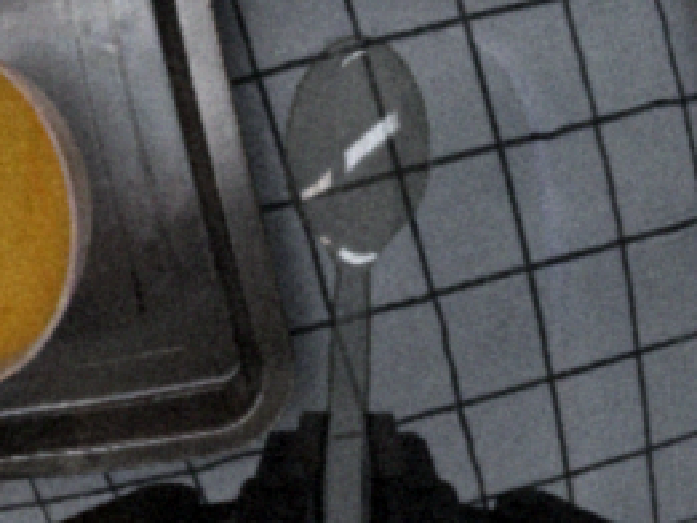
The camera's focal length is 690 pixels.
**Question:** Quick one: depth of the spot at pixel (x=177, y=505), in m? Round it.
**Answer:** 0.10

**Question:** Quick one: depth of the spot at pixel (x=190, y=126), in m? Round it.
**Answer:** 0.23

**Question:** Quick one: depth of the spot at pixel (x=268, y=182), in m? Round it.
**Answer:** 0.25

**Question:** Quick one: depth of the spot at pixel (x=484, y=358), in m? Round it.
**Answer:** 0.26

**Question:** Quick one: depth of the spot at pixel (x=161, y=281), in m? Round it.
**Answer:** 0.25

**Question:** Quick one: depth of the spot at pixel (x=20, y=321), in m? Round it.
**Answer:** 0.21

**Question:** Is the spot at pixel (x=132, y=196) more distant from the camera than 0.39 m?
**Answer:** nope

